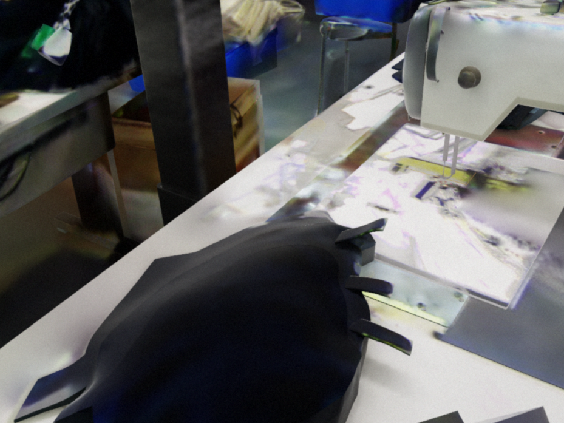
Which one is more distant from the lens: the spot at (x=172, y=45) or the white sewing machine seen at (x=500, y=67)? Tell me briefly.
That would be the spot at (x=172, y=45).
What's the depth of the spot at (x=214, y=45) in this frame? Tell me briefly.
I'd say 1.39 m.
The spot at (x=34, y=125) or the spot at (x=3, y=301), which one's closer? Tell me briefly.
Pretty sure it's the spot at (x=34, y=125).
Report the point-to-point distance between the spot at (x=34, y=125) and the white sewing machine seen at (x=500, y=67). Tell me briefly.
They're about 1.31 m apart.
What depth would a depth sensor at the camera report for the spot at (x=255, y=287)? Tell me briefly.
The camera is 0.75 m from the spot at (x=255, y=287).
What distance is the spot at (x=207, y=170) from the camera at? Tell me briefly.
I'd say 1.50 m.
